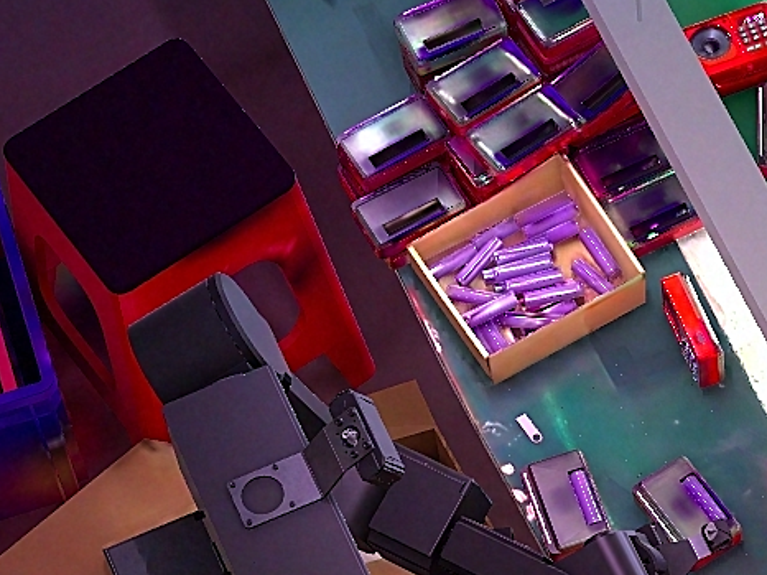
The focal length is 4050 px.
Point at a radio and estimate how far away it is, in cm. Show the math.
Position in the image: (425, 48)
Edge pixels: (403, 48), (498, 9)
Size in the image = sqrt((498 - 403)**2 + (48 - 9)**2) = 103 px
Physical size ~ 11.5 cm
Depth = focal length * physical size / size in the image = 4050 * 11.5 / 103 = 452.2 cm
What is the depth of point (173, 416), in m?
3.771
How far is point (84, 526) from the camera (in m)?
4.990
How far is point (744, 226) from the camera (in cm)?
296.5
